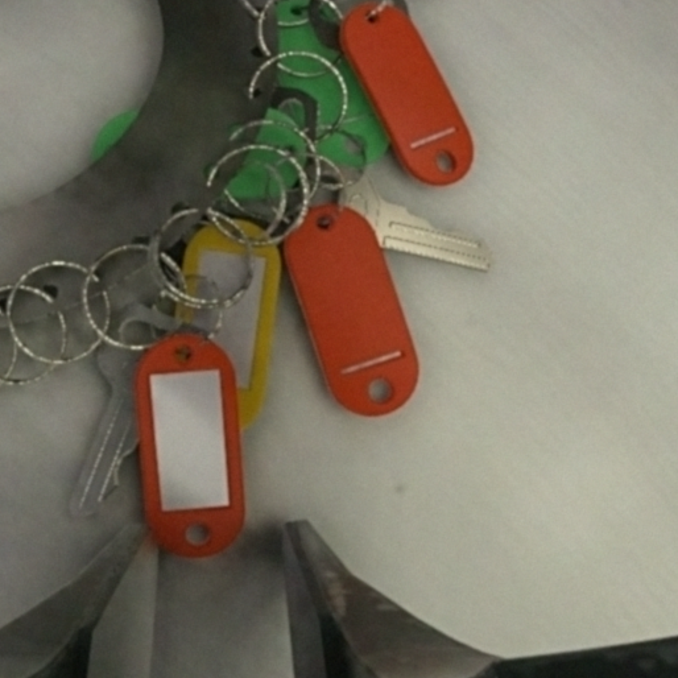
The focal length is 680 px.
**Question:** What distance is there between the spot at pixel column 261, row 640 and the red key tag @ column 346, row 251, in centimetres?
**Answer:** 9.1

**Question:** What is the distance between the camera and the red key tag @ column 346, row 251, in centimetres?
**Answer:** 15.3

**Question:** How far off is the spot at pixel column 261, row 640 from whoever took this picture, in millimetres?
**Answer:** 144

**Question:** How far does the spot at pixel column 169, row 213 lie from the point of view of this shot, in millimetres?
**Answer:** 144

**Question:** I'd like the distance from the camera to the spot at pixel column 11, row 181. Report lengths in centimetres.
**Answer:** 15.0

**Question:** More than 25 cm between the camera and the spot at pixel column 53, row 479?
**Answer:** nope

